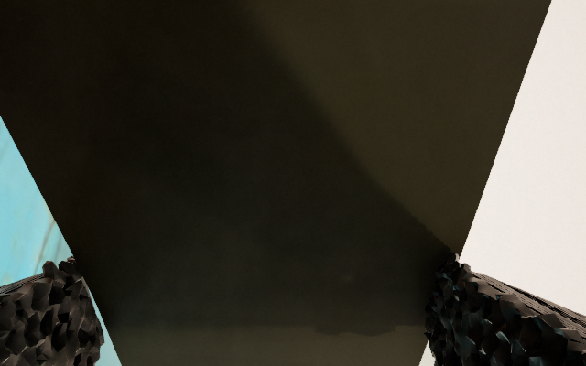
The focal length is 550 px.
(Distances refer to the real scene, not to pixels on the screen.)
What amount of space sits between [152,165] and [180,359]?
4.7 centimetres

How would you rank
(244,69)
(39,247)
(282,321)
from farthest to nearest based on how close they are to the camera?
(39,247) → (282,321) → (244,69)

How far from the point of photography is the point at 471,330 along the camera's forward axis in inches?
2.86

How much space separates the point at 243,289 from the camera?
0.293 feet

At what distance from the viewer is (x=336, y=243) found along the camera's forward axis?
0.269ft

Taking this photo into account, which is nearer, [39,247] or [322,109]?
[322,109]

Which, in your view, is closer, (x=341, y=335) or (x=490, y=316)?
(x=490, y=316)

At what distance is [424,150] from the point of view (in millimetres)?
70

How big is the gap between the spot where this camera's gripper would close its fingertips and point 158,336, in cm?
2.1

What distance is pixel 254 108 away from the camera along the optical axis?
66mm

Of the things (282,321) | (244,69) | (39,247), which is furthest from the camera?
(39,247)

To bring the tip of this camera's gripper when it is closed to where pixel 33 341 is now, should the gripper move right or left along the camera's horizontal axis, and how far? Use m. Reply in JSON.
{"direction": "left", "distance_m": 0.028}

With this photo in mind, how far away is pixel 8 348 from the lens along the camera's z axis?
66 mm

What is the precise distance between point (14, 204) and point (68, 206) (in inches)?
7.25

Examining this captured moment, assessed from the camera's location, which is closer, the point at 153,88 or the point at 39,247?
the point at 153,88

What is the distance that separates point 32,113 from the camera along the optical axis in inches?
2.60

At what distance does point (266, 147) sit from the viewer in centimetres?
7.0

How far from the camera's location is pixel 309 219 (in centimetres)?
7.9

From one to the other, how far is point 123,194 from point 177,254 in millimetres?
14

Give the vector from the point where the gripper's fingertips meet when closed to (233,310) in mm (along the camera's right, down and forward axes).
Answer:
(-5, 2, 0)

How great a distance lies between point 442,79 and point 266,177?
0.03 m

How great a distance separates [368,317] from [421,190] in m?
0.03

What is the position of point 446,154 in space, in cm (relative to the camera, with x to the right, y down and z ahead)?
(2.0, -0.4, 7.1)

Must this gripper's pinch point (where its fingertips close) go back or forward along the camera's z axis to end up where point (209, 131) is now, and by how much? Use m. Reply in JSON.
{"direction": "back", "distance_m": 0.025}

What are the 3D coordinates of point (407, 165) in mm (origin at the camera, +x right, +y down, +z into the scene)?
(15, -2, 72)

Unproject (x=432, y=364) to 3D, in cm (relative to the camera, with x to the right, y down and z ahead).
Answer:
(14.8, 19.3, 58.8)
